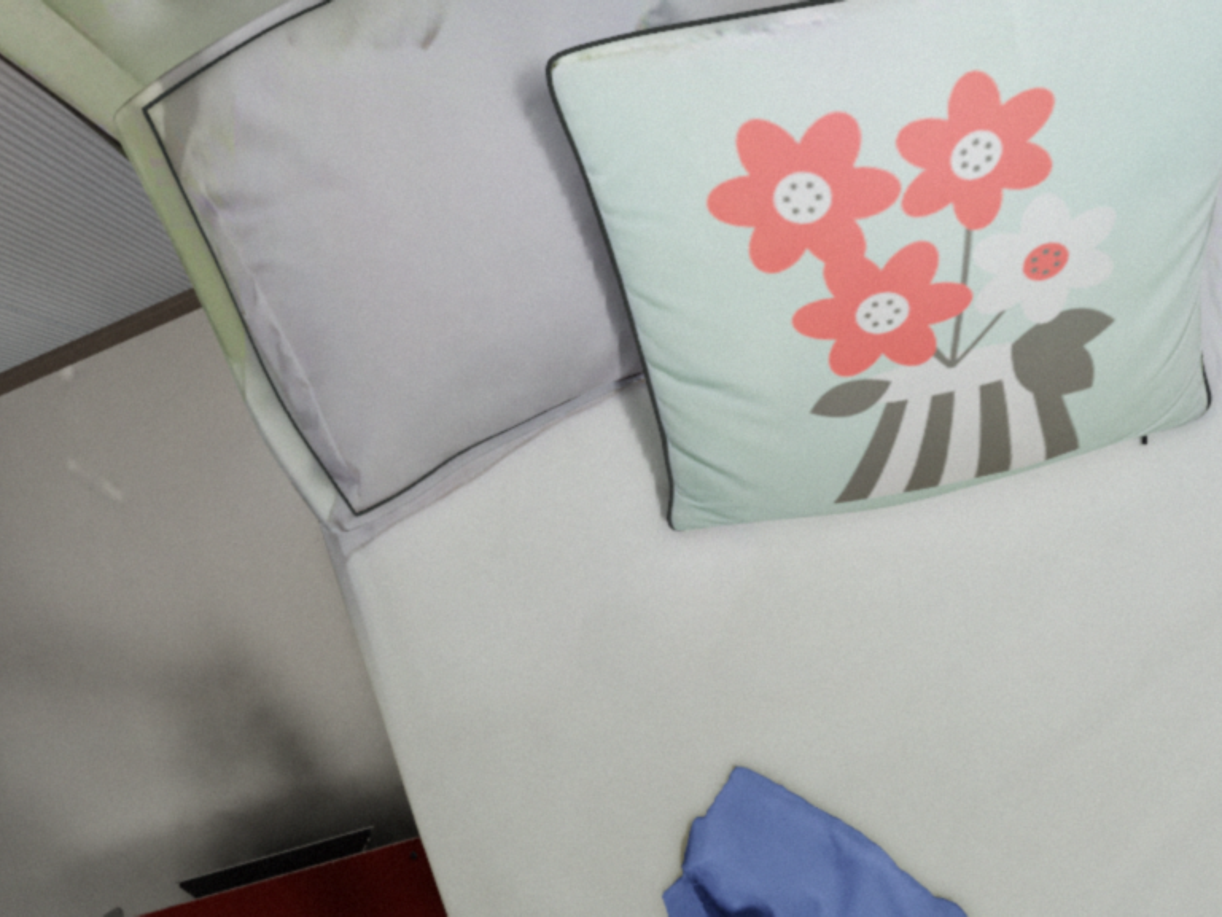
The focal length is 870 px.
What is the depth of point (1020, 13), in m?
0.480
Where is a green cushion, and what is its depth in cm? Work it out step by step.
Position in the image: (850, 153)
Opposite edges: (620, 293), (1218, 189)
Span in pixels = √((1218 - 620)² + (293 - 189)²) = 607 px
True span ≈ 38.2 cm
Depth = focal length · true span / span in pixels = 870 · 38.2 / 607 = 54.8 cm
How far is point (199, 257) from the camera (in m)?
0.746
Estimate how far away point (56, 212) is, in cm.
112.3
